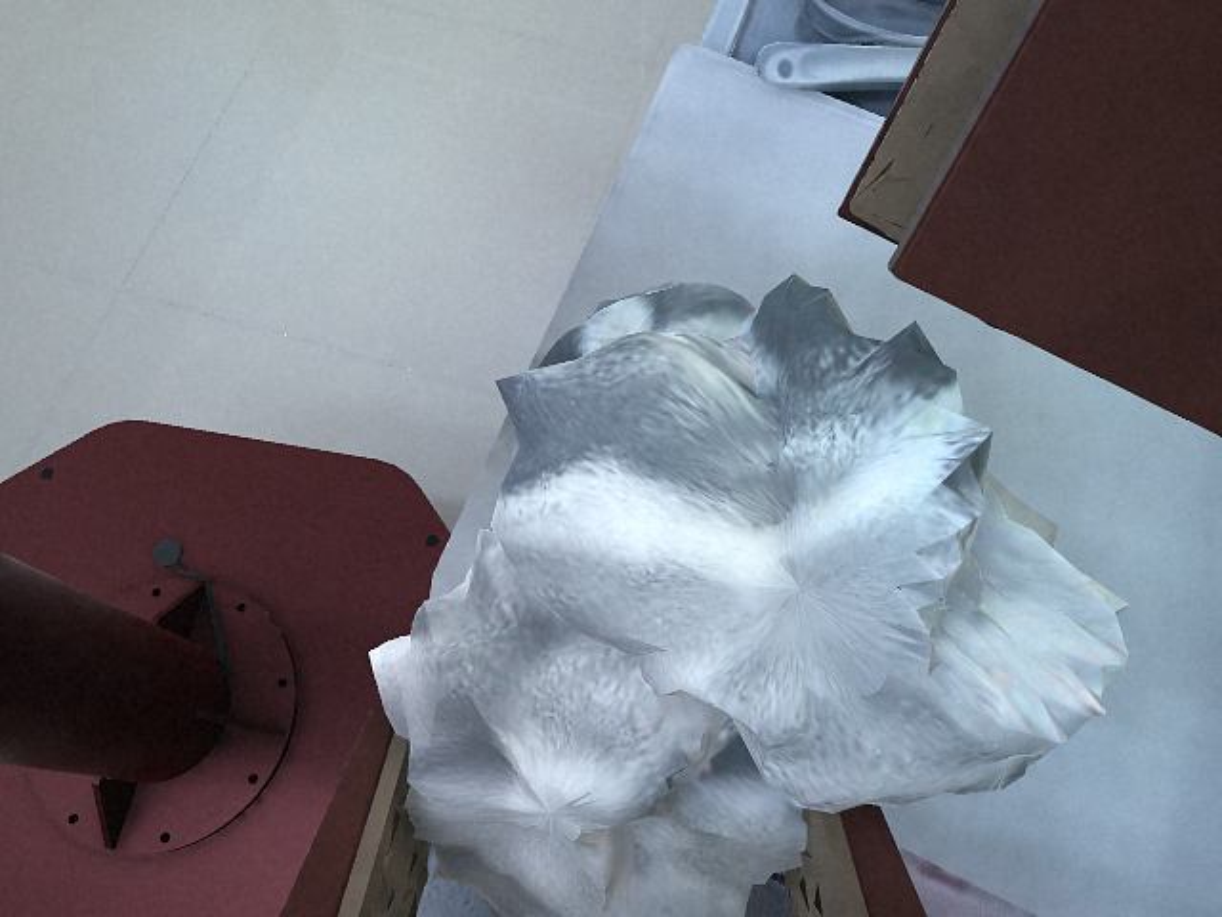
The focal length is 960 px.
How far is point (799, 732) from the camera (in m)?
0.086
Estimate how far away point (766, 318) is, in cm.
9.7
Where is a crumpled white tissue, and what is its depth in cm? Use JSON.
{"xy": [678, 660], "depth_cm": 9.0}
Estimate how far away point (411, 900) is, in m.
0.113
